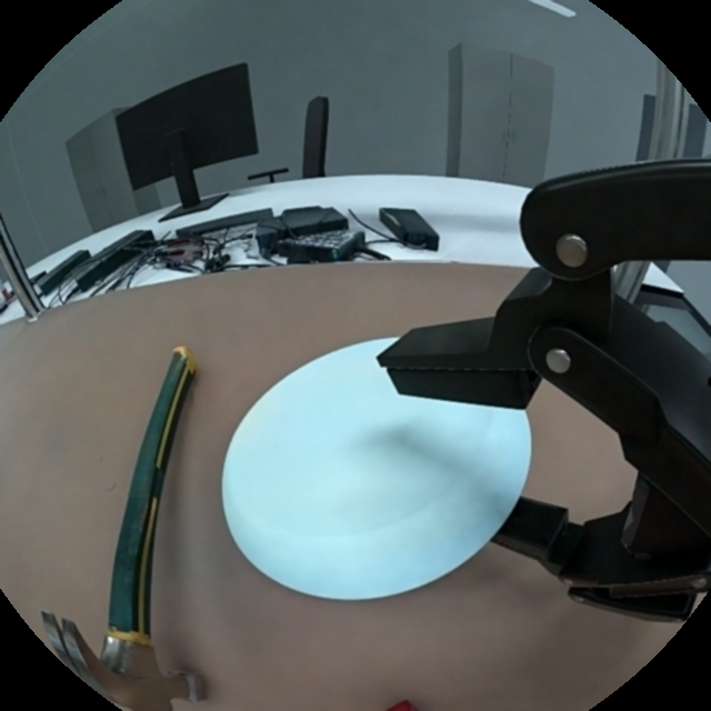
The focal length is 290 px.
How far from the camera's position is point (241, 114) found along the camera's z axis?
2.092 ft

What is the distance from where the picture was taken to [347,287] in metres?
0.344

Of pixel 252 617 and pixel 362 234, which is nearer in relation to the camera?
pixel 252 617

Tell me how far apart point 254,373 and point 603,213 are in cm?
25.9

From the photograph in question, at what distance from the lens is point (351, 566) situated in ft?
0.275

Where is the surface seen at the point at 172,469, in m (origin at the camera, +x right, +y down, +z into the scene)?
(-0.140, 0.087, 0.183)

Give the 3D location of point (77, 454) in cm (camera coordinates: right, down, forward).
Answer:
(-27.2, 9.7, 18.2)

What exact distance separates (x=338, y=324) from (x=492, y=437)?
211 millimetres

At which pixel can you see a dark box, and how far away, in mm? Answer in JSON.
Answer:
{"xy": [336, 248], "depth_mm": 392}

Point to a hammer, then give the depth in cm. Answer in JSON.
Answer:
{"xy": [136, 546], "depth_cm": 9.7}

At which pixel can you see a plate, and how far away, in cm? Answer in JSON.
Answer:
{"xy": [341, 514], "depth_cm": 9.8}

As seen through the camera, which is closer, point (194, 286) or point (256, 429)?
point (256, 429)

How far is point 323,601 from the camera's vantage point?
0.123m

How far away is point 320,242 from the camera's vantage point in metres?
0.410

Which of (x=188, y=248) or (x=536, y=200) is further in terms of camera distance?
(x=188, y=248)

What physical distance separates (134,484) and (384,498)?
14.4 centimetres

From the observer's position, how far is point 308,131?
1.299m

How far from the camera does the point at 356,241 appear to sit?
419 millimetres

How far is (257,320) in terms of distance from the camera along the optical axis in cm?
30.7

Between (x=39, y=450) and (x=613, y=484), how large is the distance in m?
0.557
